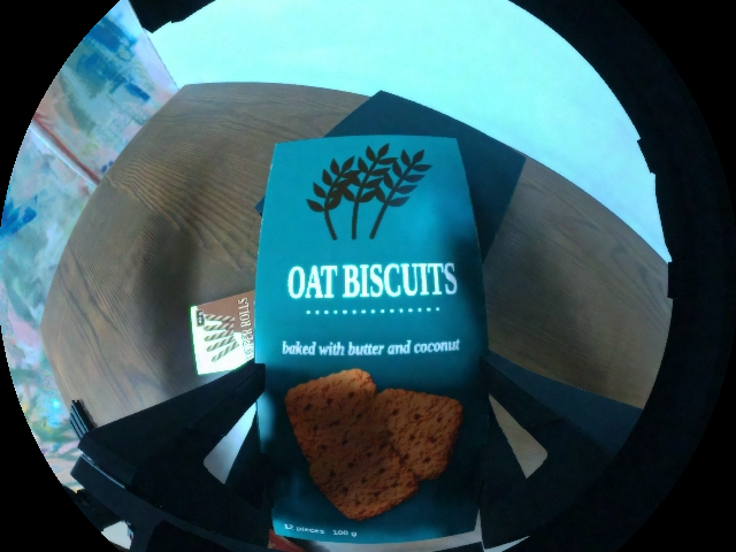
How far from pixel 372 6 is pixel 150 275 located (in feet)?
1.737

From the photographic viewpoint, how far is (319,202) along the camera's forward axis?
86 millimetres

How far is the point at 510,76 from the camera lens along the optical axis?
0.864 ft

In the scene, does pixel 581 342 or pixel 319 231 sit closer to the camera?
pixel 319 231

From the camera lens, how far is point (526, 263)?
26.3 cm

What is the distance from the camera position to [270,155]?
322 mm

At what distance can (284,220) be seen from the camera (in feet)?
0.280

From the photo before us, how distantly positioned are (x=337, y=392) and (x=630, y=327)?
1.414ft

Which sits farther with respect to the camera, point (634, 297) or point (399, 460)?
point (634, 297)

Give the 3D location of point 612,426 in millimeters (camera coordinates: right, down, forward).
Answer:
(44, 27, 25)

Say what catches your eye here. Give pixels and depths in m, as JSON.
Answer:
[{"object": "teal cookie box", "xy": [384, 468], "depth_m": 0.066}]

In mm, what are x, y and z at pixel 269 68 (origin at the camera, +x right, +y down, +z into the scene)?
(-232, -490, 432)

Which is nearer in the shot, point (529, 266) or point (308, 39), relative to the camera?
point (529, 266)

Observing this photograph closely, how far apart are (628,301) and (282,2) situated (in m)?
0.774

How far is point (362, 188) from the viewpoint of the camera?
87 mm

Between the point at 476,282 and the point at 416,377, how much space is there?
36 mm

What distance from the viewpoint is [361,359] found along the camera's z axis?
0.074 metres

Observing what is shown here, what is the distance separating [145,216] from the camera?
1.001ft
